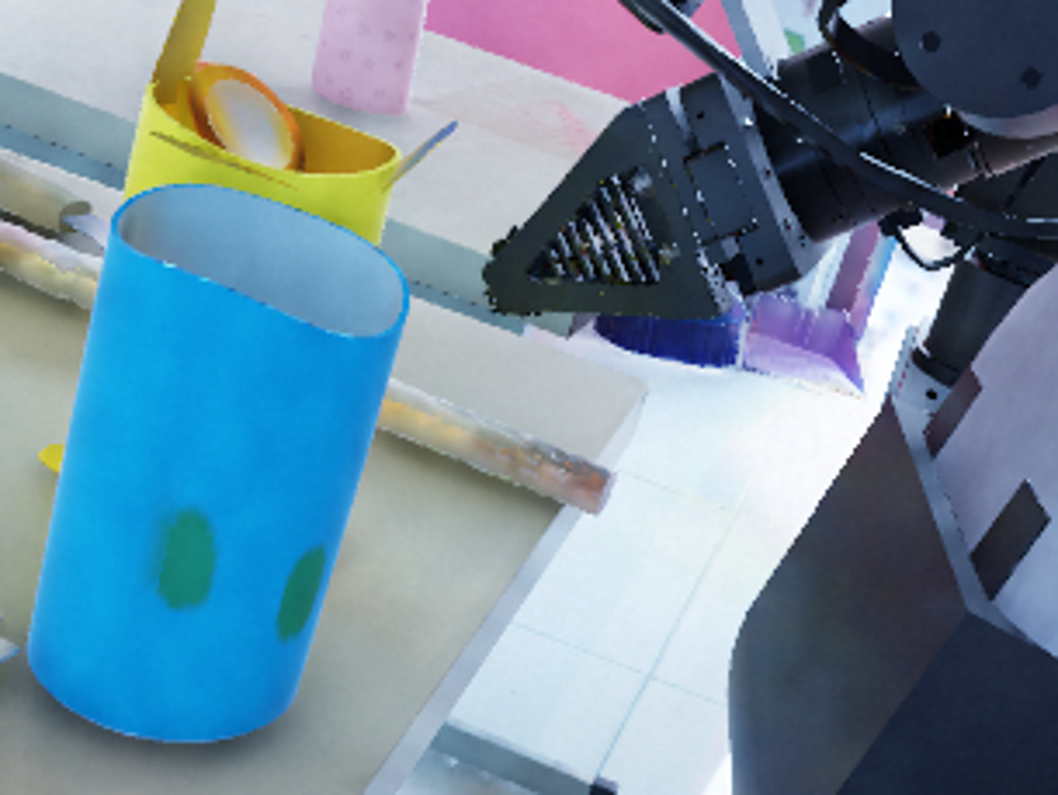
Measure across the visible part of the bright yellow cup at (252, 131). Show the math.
Real span ≈ 7.1 cm
Edges: (156, 67), (385, 220)
Span in pixels = sqrt((385 - 156)^2 + (220 - 67)^2) = 275 px
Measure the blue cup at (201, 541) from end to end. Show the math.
Real span ≈ 13.1 cm
Edges: (160, 738), (273, 201)
Span in pixels = sqrt((273 - 160)^2 + (738 - 201)^2) = 549 px
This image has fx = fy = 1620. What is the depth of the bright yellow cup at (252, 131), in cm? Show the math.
Distance from the camera = focal length * real span / span in pixels = 1620 * 7.1 / 275 = 41.8 cm
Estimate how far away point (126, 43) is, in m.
1.039
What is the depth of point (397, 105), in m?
1.070
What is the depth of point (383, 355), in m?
0.362
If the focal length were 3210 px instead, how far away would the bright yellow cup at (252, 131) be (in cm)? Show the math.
Distance from the camera = focal length * real span / span in pixels = 3210 * 7.1 / 275 = 82.9 cm
